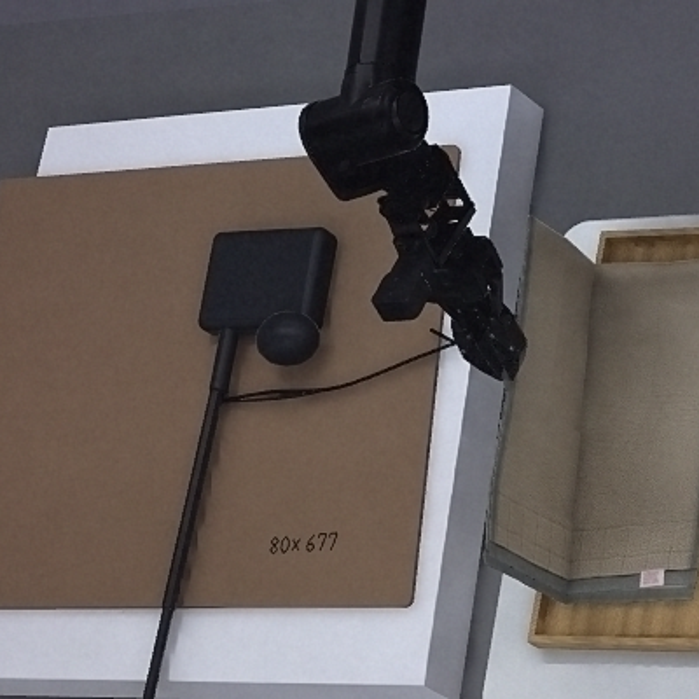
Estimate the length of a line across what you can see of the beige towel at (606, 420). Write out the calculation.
Physical size ≈ 39.4 cm
Edges: (585, 602), (625, 264)
Size in the image = sqrt((625 - 585)^2 + (602 - 264)^2) = 340 px
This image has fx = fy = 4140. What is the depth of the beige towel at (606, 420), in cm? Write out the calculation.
Depth = focal length * physical size / size in the image = 4140 * 39.4 / 340 = 479.8 cm
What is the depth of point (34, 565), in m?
5.922
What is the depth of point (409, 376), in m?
5.690
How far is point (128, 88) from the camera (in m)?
6.290
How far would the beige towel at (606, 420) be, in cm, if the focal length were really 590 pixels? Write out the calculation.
Depth = focal length * physical size / size in the image = 590 * 39.4 / 340 = 68.4 cm
